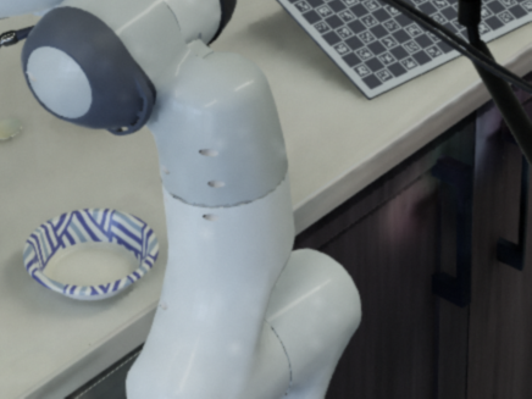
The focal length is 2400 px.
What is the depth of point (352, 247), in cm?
292.1
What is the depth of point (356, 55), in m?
2.950
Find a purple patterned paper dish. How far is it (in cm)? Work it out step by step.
Position in the image: (64, 260)
Opposite edges: (23, 254), (158, 254)
Size in pixels = 158 - 23 = 135 px
Real size: about 15.0 cm
Depth = focal length * real size / size in pixels = 2400 * 15.0 / 135 = 266.7 cm
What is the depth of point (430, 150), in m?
2.948
